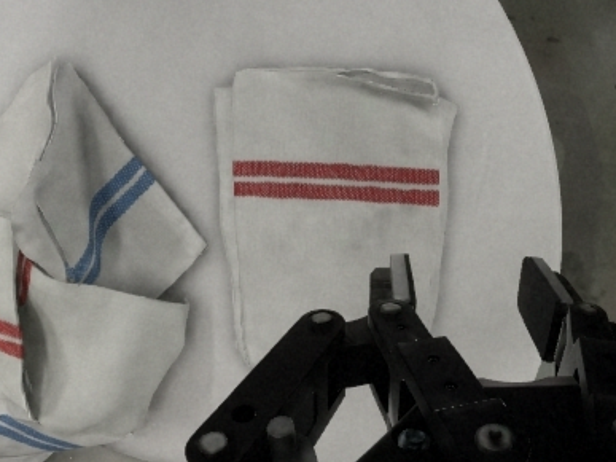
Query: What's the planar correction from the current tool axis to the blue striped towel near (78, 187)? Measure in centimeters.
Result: 22.7 cm to the left and 1.3 cm up.
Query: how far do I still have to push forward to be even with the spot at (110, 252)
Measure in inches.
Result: About 5.0 in.
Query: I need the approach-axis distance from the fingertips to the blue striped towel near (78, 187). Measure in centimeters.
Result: About 11.0 cm.
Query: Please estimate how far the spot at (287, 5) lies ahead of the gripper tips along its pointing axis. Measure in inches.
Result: About 6.1 in.
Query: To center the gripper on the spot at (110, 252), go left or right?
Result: Left.
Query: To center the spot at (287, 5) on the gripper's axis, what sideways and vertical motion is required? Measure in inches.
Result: 3.4 in to the left and 4.7 in up.
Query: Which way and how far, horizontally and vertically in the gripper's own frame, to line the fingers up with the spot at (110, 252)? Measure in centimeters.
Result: 22.2 cm to the left and 4.3 cm down.
